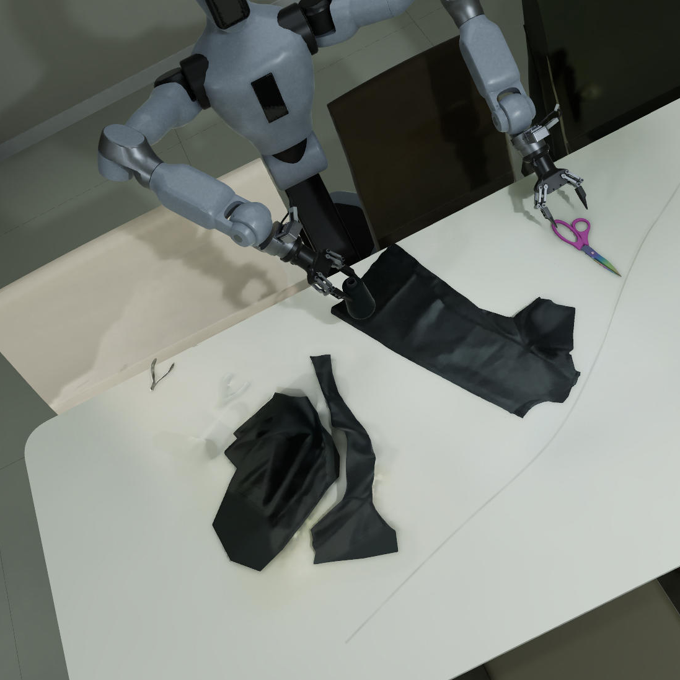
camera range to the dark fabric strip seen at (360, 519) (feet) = 6.3
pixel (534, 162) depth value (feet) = 6.9
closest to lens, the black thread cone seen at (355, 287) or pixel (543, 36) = black thread cone seen at (355, 287)
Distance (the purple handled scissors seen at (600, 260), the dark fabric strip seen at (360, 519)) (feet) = 2.8
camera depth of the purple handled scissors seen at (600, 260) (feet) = 6.9
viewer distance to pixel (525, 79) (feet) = 11.6
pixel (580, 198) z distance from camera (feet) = 7.0
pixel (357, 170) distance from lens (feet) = 8.0
